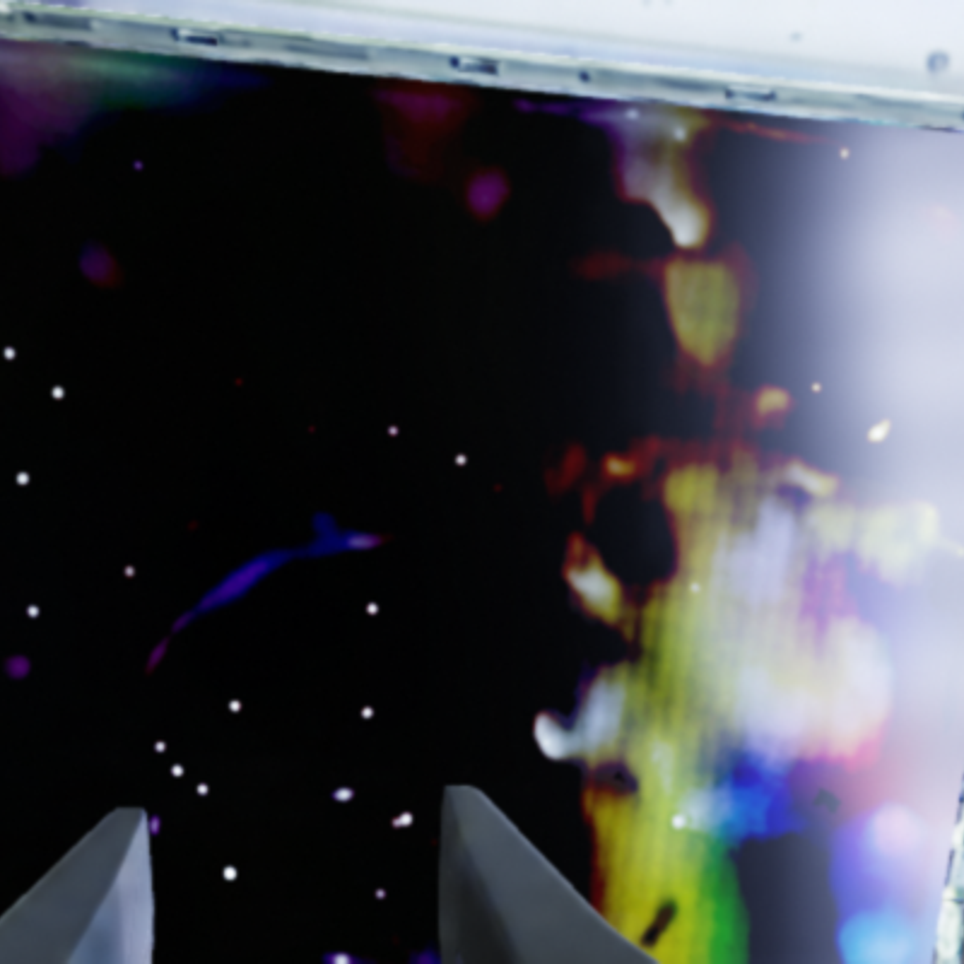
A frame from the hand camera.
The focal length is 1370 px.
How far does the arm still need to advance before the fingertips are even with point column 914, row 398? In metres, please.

Still 0.084 m.

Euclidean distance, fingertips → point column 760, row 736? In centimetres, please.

10.4 cm from the fingertips.

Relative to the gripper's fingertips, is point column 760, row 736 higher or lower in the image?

Point column 760, row 736 is higher in the image.

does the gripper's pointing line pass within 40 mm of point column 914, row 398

no

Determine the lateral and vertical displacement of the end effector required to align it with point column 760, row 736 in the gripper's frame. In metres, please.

It's 0.068 m to the right and 0.037 m down in the gripper's frame.

